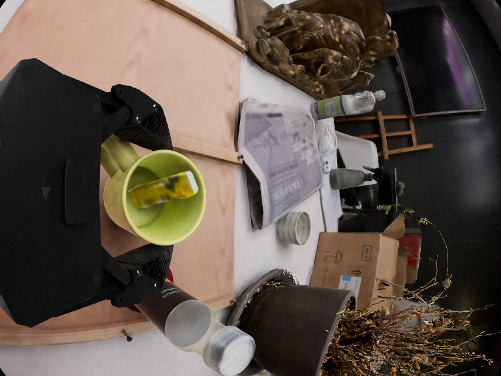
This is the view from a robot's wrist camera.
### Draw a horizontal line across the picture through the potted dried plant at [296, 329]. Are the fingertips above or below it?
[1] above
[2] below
[1]

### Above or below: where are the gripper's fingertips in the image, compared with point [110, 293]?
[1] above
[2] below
[1]

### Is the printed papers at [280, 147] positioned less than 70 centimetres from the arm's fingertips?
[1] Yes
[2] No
[1]

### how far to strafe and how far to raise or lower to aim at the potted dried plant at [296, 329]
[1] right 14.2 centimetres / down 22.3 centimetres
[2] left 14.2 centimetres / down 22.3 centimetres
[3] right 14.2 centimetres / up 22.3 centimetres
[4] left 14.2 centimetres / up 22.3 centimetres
[1]

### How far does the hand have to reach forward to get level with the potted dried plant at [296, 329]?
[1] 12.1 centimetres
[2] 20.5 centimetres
[1]

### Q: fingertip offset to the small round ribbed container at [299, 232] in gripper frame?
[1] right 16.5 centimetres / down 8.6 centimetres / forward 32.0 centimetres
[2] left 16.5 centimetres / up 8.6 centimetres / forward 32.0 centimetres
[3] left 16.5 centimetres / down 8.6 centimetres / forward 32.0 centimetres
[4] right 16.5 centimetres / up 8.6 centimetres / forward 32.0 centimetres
[1]

